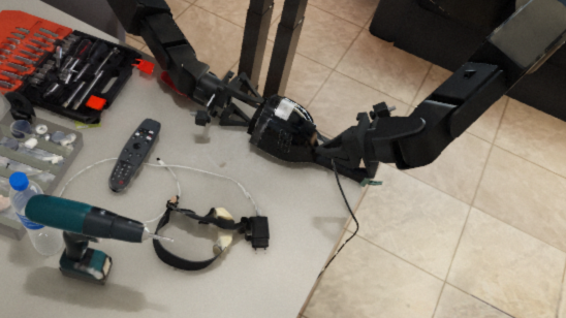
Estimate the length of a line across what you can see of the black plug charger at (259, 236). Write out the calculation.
Actual span ~ 6.7 cm
Edges: (258, 216), (260, 247)
Span in pixels = sqrt((260 - 258)**2 + (247 - 216)**2) = 31 px
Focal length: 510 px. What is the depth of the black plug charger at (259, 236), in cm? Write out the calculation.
Distance = focal length * actual span / span in pixels = 510 * 6.7 / 31 = 110.2 cm
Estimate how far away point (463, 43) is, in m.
2.639
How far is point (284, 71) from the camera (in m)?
1.481
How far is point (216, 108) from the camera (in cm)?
120.8
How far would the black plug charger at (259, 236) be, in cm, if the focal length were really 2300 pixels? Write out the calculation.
Distance = focal length * actual span / span in pixels = 2300 * 6.7 / 31 = 497.1 cm
